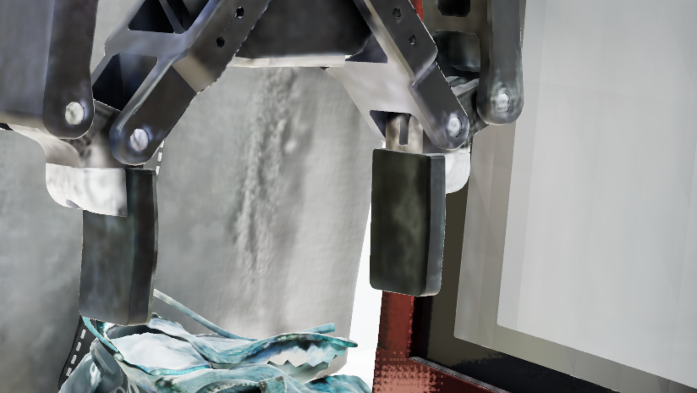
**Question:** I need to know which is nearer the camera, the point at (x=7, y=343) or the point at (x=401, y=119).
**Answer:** point at (x=401, y=119)

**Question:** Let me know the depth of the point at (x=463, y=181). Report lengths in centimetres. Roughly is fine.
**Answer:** 59

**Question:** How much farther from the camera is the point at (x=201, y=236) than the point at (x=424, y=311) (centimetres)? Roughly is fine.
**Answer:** 23

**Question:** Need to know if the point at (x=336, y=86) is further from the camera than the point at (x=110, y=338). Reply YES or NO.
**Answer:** YES

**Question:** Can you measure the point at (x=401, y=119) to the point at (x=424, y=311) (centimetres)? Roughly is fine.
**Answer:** 22

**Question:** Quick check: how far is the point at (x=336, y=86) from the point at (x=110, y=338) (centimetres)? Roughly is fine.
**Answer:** 21

